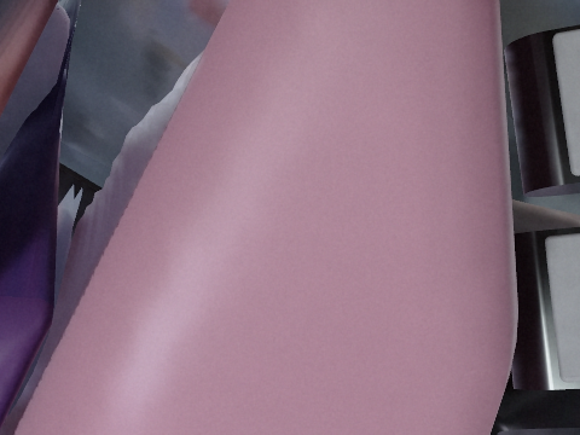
The point at <150, 186> is less than 29 centimetres from camera, true?
(a) Yes
(b) No

a

the depth at the point at <174, 270>?
(a) 12 centimetres
(b) 17 centimetres

a

How far into the scene is the point at <415, 264>, counting from the camera?
(a) 23 centimetres
(b) 33 centimetres
(c) 12 centimetres
(d) 17 centimetres

c

Given 30 centimetres, is the point at <227, 93> nearer the camera than that?
(a) No
(b) Yes

b

